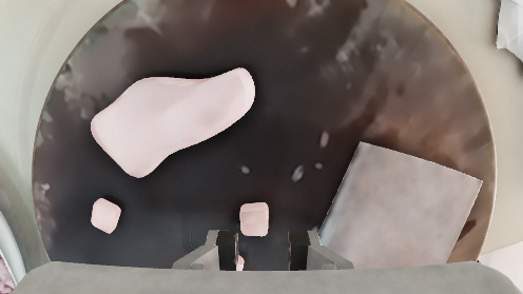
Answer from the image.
**The pale pink cube at <254, 218> sideways from the fingers: how far?**
Left 0.005 metres

**How far is point <56, 119> displaced sideways from the gripper fingers?**
Left 0.121 metres

**Does aligning the hand with point <311, 178> involve moving right?**
Yes

